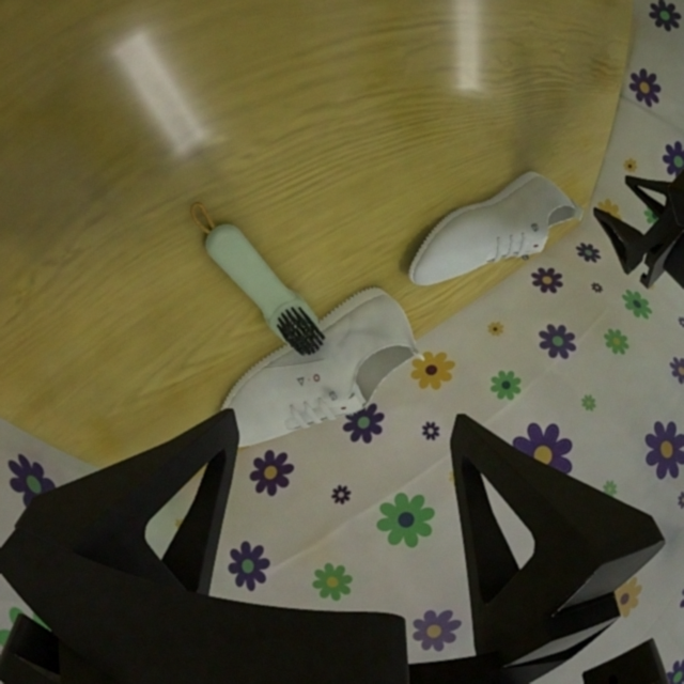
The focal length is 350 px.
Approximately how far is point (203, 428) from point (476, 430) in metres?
0.08

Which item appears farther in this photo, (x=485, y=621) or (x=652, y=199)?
(x=652, y=199)

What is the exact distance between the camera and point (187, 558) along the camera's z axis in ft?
0.27

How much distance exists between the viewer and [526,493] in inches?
2.45

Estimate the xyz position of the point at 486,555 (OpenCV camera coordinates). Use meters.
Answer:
(0.042, 0.063, 0.083)

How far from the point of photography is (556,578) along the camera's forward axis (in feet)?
0.15

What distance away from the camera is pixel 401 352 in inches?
15.19

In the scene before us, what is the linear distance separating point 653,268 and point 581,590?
34.1 centimetres

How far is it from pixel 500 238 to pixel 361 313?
0.18 meters

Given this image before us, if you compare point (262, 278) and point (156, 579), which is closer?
point (156, 579)

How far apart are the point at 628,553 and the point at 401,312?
1.101 ft

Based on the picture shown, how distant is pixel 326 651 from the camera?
0.03 meters

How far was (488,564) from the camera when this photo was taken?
8.1 centimetres

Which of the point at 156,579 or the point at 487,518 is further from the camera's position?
the point at 487,518

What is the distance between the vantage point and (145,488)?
6.0cm

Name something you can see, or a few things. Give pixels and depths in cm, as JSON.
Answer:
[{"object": "white shoe", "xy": [498, 224], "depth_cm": 34.7}, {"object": "light green shoe brush", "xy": [286, 317], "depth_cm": 30.6}]

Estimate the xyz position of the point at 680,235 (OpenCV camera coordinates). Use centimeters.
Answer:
(32.8, -10.3, 21.2)

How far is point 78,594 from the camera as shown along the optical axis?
32 millimetres
